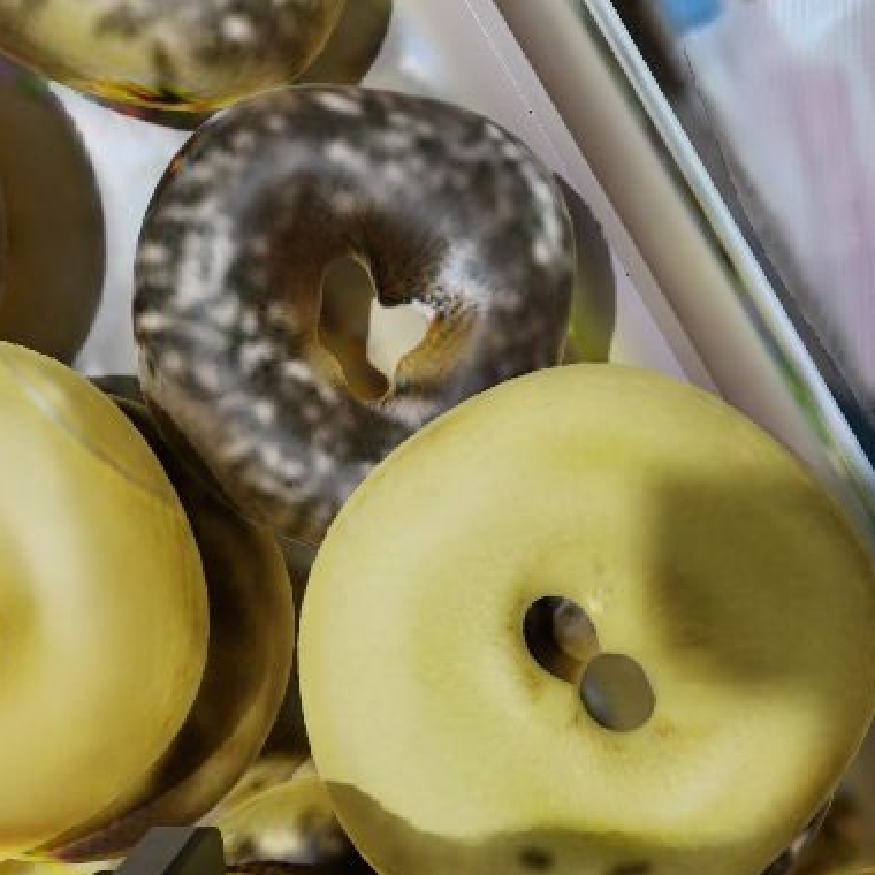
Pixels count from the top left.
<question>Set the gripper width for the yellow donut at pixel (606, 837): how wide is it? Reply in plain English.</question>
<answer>The physical width of the yellow donut at pixel (606, 837) comes out to 3.2 inches.</answer>
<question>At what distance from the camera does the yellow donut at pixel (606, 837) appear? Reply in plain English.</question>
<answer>Looking through the camera, the yellow donut at pixel (606, 837) is about 6.8 inches away.</answer>
